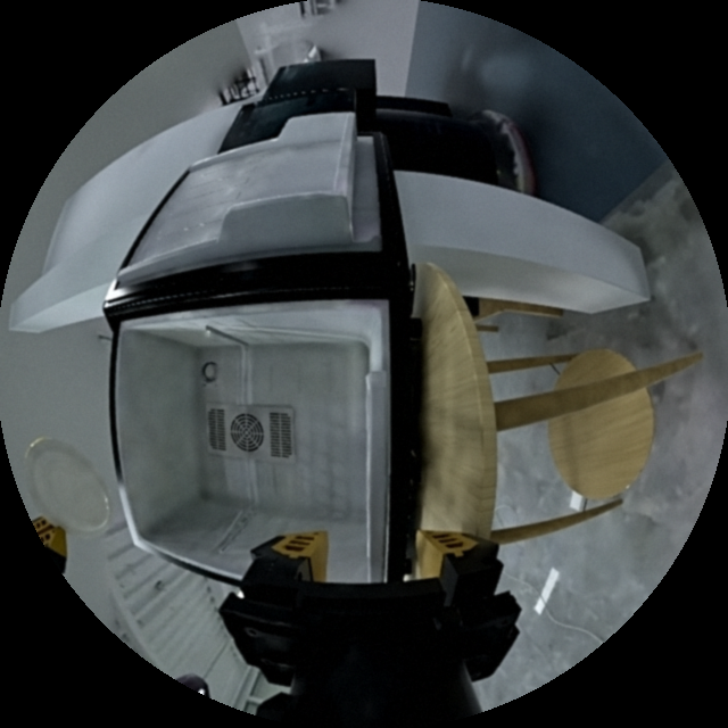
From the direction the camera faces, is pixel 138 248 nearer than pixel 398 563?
No

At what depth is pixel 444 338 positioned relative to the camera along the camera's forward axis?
0.21 m

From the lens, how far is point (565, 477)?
0.46m

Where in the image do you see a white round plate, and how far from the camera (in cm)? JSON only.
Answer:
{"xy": [104, 487], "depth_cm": 20.6}

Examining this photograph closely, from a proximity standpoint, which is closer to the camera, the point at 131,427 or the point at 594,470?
the point at 131,427

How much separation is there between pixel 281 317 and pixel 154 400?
30.7cm

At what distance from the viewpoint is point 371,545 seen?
0.11 m

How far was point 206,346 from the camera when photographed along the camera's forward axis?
18.51 inches

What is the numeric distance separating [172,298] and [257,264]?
0.13 metres

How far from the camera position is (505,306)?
0.77 m

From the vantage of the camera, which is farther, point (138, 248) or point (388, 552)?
point (138, 248)

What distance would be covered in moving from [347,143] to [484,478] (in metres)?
0.37

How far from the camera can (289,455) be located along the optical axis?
45.5cm

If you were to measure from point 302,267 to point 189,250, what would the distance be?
0.492 ft

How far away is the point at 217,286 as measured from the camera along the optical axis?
0.24m

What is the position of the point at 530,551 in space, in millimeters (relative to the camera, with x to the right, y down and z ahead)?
(772, 867, 766)

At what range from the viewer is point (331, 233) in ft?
0.76

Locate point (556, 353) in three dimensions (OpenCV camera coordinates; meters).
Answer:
(0.781, -0.044, 0.821)
